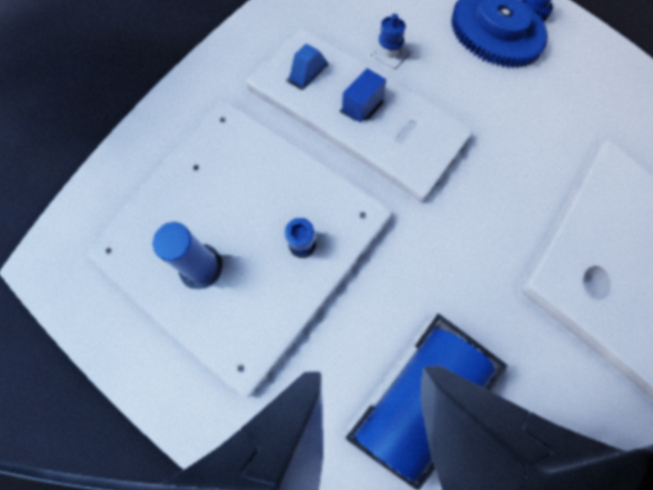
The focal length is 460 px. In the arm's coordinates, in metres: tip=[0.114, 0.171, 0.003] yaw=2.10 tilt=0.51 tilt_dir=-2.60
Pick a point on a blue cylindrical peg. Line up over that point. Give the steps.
Blue cylindrical peg: pixel (179, 251)
Where the gripper would land: (354, 386)
Gap right in the image ≈ -0.066 m
Gap up in the image ≈ 0.053 m
Image right, in the arm's axes = (cos(yaw), sin(yaw)) = (cos(2.10), sin(2.10)) = (-0.505, 0.863)
Image up, in the arm's axes = (-sin(yaw), cos(yaw)) = (-0.863, -0.505)
Move = gap right × image right + gap up × image up = -0.066 × (-0.505, 0.863) + 0.053 × (-0.863, -0.505) = (-0.012, -0.084) m
Goal = tip + move = (0.114, 0.171) + (-0.012, -0.084) = (0.102, 0.087) m
Length of the move = √((-0.012)² + (-0.084)²) = 0.085 m
Lined up already (within 0.02 m)? 0.085 ≥ 0.02, so no
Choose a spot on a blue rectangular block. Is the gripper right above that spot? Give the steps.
Blue rectangular block: pixel (365, 86)
Where the gripper would land: (354, 386)
Gap right in the image ≈ 0.012 m
Gap up in the image ≈ 0.141 m
Image right, in the arm's axes = (cos(yaw), sin(yaw)) = (cos(2.10), sin(2.10)) = (-0.505, 0.863)
Image up, in the arm's axes = (-sin(yaw), cos(yaw)) = (-0.863, -0.505)
Move = gap right × image right + gap up × image up = 0.012 × (-0.505, 0.863) + 0.141 × (-0.863, -0.505) = (-0.128, -0.061) m
Goal = tip + move = (0.114, 0.171) + (-0.128, -0.061) = (-0.014, 0.110) m
Length of the move = √((-0.128)² + (-0.061)²) = 0.142 m
Lined up (within 0.02 m)? 0.142 ≥ 0.02, so no
